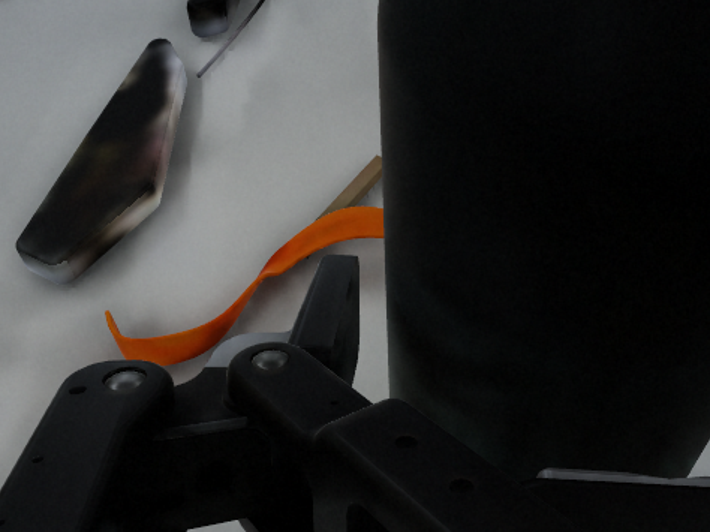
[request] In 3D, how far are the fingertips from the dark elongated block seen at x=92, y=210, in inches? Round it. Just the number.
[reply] 9
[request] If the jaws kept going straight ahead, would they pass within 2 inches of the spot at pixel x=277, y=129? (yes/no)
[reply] No
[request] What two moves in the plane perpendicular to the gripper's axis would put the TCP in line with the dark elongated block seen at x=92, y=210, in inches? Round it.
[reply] 7 to the left, then 2 down
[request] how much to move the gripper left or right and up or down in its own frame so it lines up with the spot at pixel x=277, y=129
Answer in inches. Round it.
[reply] 4 to the left, then 1 down
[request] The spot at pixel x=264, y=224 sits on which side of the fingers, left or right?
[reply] left
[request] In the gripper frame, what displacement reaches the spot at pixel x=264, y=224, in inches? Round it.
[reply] 4 to the left, then 2 down, then 7 forward
